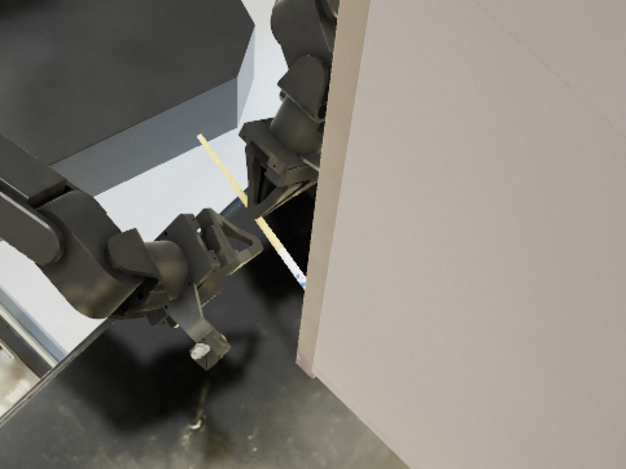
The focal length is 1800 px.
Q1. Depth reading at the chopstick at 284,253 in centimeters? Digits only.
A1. 180

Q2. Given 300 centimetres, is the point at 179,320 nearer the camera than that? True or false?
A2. true

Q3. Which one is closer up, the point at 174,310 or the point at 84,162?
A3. point at 174,310

